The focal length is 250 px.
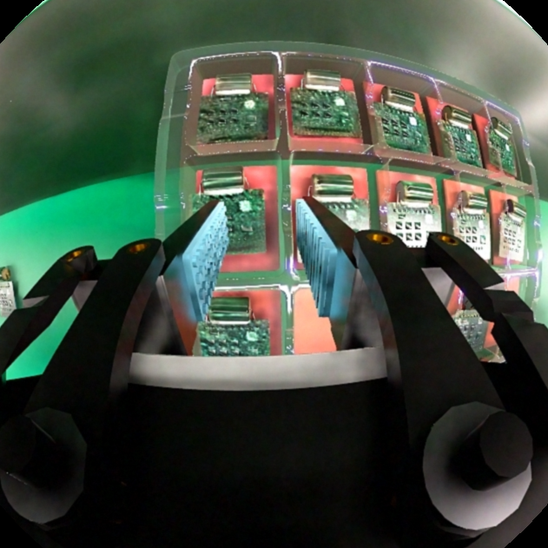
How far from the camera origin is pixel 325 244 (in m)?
0.064

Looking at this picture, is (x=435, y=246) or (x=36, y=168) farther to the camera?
(x=36, y=168)

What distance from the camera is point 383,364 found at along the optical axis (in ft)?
0.089

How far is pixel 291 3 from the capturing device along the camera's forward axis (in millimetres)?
148

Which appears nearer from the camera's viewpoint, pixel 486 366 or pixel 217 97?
pixel 486 366

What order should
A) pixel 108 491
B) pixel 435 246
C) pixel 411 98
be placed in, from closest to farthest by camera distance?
1. pixel 108 491
2. pixel 435 246
3. pixel 411 98

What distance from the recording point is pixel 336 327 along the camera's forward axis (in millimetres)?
62

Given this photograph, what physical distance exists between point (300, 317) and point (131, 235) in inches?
5.61

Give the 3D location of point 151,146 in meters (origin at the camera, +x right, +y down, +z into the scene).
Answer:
(-0.099, -0.103, 0.163)

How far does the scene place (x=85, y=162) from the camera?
162 mm

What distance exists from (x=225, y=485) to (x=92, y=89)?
31.0 cm

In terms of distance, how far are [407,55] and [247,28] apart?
0.542ft

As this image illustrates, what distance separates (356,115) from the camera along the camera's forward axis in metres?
0.153

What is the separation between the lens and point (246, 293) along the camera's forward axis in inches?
6.70

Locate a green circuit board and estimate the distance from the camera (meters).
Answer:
[244, 105], 0.150 meters

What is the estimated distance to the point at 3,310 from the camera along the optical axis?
0.163m

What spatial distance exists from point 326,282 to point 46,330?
10.95 inches

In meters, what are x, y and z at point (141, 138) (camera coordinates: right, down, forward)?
(-0.110, -0.112, 0.162)
